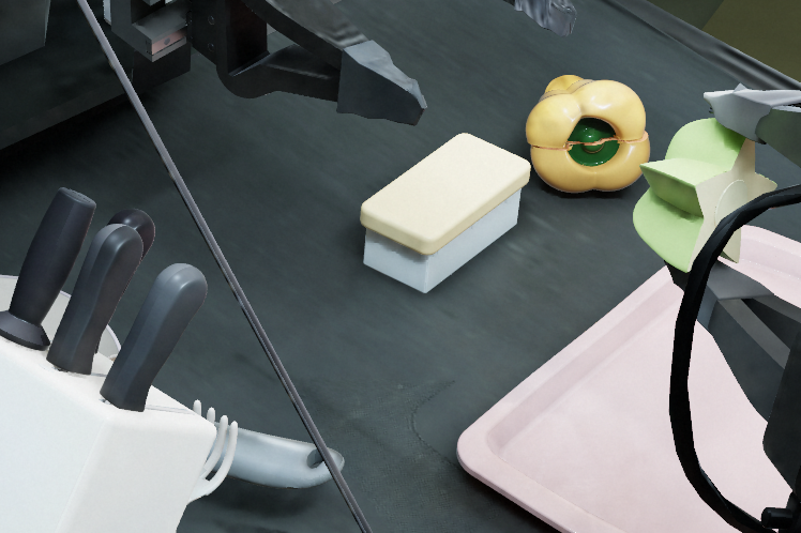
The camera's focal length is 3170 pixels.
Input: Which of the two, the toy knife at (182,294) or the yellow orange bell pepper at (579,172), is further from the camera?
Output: That would be the yellow orange bell pepper.
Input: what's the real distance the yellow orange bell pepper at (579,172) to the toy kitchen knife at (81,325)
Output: approx 0.382m
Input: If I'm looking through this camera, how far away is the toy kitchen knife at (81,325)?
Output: Around 1.061m.
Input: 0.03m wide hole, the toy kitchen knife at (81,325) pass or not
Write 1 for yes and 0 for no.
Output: 1
